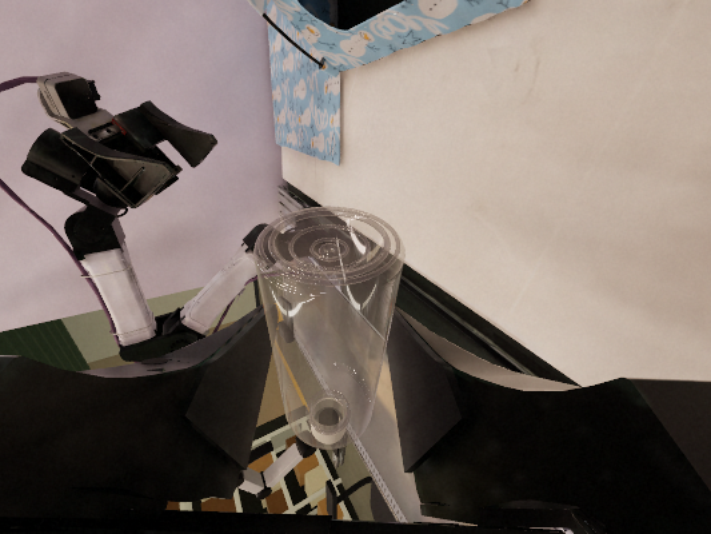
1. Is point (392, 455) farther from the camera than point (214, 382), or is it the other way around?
point (392, 455)
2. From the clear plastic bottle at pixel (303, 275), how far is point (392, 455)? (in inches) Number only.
24.7
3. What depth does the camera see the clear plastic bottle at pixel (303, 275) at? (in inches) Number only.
3.4
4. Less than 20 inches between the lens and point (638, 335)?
Yes
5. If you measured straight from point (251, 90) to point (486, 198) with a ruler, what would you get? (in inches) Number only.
26.9
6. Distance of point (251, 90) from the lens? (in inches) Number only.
27.2
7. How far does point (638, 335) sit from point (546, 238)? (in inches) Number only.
3.7
